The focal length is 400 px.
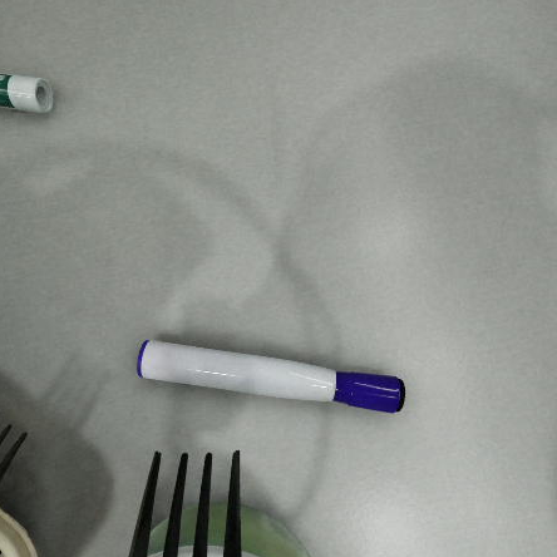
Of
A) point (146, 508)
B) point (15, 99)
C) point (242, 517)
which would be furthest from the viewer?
point (15, 99)

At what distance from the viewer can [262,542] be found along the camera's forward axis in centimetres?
14.5

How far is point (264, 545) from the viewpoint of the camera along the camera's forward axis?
0.470 feet

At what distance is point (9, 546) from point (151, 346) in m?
0.092

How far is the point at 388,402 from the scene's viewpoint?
0.605 ft

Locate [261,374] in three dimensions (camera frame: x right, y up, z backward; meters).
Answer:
(-0.009, -0.047, -0.184)

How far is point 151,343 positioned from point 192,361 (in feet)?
0.078

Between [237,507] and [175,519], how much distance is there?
0.014 metres

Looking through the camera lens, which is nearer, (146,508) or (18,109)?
(146,508)

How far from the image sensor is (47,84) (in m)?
0.232

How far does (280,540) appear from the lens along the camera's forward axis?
0.517ft

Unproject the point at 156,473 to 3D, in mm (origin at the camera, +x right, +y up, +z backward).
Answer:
(-30, -48, -90)

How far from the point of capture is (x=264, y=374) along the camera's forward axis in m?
0.184

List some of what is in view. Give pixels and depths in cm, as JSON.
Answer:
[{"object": "thick white marker", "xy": [223, 370], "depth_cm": 18.3}, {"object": "green marker", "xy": [1, 90], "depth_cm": 22.1}]

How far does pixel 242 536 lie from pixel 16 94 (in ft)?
0.829

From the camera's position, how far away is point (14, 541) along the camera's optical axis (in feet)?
0.440

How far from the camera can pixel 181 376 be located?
18.4 cm
